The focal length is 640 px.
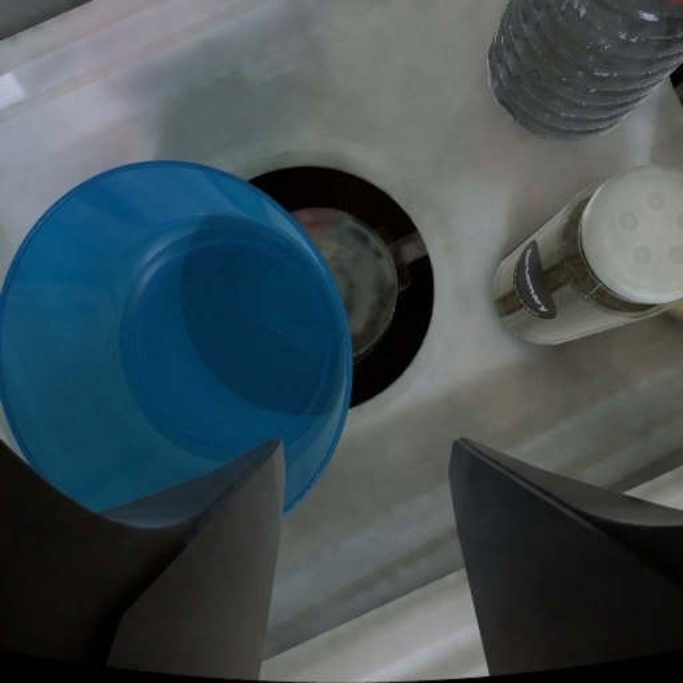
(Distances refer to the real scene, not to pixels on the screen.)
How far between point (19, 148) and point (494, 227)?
7.66 inches

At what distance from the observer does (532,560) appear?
8.3 cm

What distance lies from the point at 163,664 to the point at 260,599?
0.05 m

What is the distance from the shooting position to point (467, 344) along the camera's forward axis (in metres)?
0.26

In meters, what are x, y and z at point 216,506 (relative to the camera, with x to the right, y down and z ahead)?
(-0.015, 0.020, 0.075)

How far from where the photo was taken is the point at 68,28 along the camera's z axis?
0.794ft

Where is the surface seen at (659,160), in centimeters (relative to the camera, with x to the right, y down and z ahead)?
(13.5, -7.7, 27.0)

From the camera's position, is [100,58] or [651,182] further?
[100,58]

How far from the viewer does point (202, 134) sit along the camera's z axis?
0.867 ft

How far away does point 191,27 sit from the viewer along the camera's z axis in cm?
25.4

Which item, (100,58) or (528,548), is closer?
(528,548)

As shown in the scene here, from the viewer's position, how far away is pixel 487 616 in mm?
107

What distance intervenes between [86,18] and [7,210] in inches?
3.19

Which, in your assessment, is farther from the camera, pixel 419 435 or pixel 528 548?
pixel 419 435

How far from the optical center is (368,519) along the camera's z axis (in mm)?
248

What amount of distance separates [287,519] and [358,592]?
1.52 inches

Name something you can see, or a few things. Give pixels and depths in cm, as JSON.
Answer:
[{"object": "spice jar", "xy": [539, 291], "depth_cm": 20.9}]

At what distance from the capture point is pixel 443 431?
25.4 centimetres
